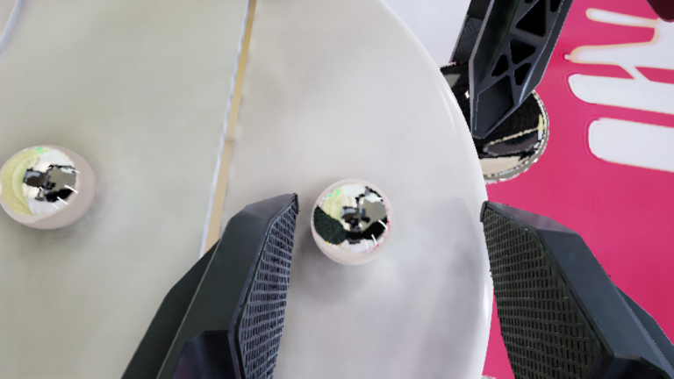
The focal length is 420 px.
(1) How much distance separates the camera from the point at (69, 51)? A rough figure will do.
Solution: Approximately 5 inches
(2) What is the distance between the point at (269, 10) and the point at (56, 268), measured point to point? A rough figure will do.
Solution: Approximately 4 inches
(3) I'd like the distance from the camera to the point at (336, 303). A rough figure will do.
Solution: Approximately 4 inches
